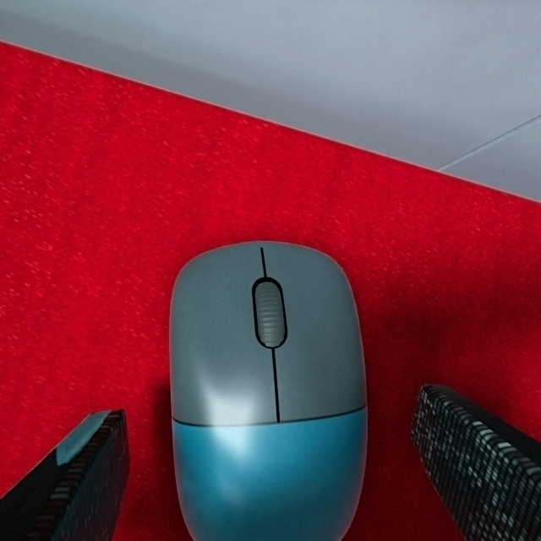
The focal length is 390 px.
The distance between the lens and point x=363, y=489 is 14.0 cm.
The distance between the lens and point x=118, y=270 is 13.2 cm.
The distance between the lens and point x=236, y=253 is 12.0 cm.
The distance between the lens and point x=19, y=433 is 12.6 cm.
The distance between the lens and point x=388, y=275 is 14.4 cm.
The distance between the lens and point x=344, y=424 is 10.2 cm.
